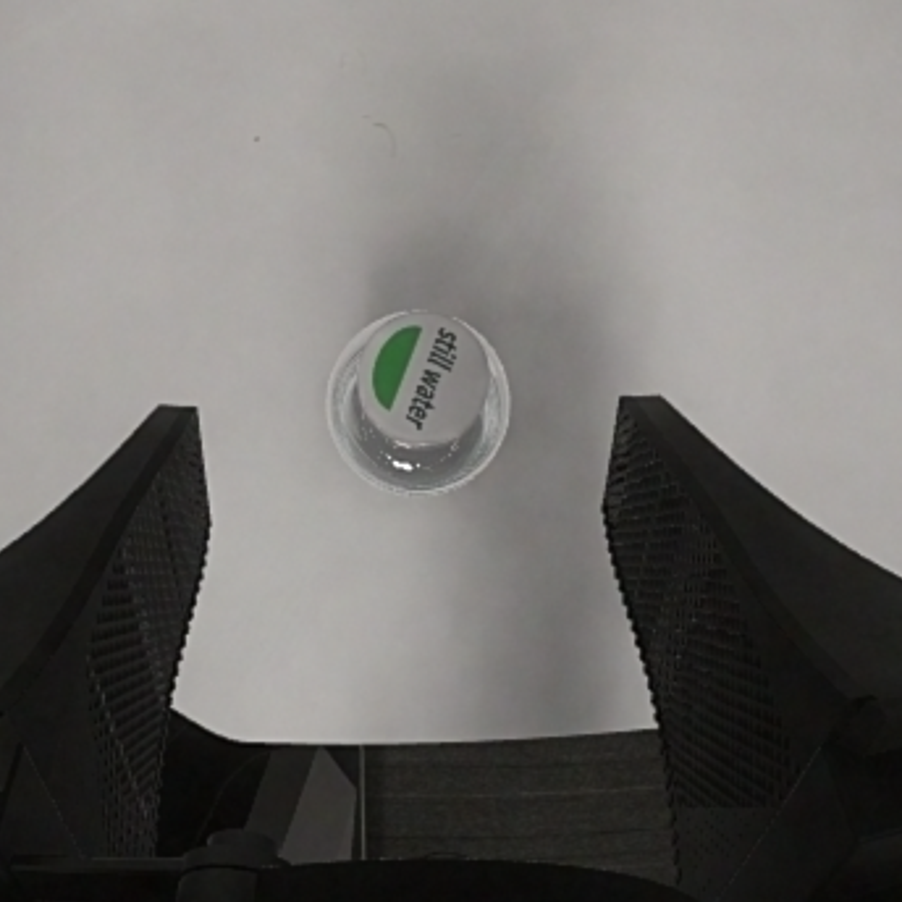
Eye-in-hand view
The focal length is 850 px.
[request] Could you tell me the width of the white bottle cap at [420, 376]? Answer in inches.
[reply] 1.2 inches
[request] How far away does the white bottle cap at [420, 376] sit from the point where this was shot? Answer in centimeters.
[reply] 19.2 centimeters
